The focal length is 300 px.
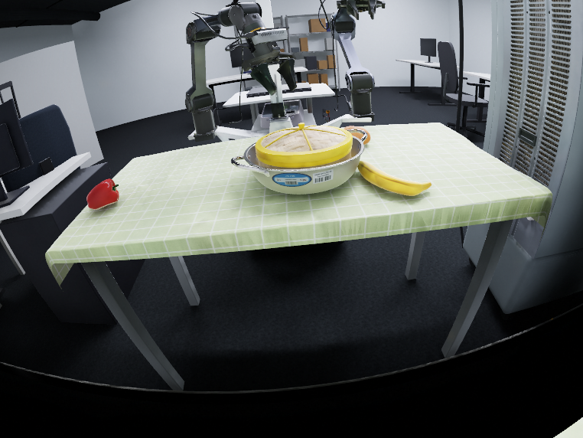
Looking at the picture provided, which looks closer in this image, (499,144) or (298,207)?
(298,207)

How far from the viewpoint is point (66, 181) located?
3.947 ft

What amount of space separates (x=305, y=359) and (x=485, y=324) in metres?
0.79

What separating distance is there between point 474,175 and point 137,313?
4.977ft

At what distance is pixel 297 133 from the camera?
63.3cm

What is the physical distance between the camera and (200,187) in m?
0.72

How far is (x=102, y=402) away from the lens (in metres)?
0.88

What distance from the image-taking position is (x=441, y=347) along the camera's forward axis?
1005mm

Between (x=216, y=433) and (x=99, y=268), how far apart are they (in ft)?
2.21

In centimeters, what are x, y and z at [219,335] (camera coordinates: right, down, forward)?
(-30.6, 49.9, 118.6)

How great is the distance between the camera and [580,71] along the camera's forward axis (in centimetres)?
45.8

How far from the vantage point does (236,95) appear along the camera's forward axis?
1513 mm

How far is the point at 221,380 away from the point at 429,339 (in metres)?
0.83

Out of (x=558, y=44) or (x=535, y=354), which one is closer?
(x=558, y=44)

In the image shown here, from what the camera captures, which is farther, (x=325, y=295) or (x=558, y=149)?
(x=325, y=295)

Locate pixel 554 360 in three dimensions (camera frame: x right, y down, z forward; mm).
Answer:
(1088, 585, 793)

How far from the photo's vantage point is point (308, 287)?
4.552ft
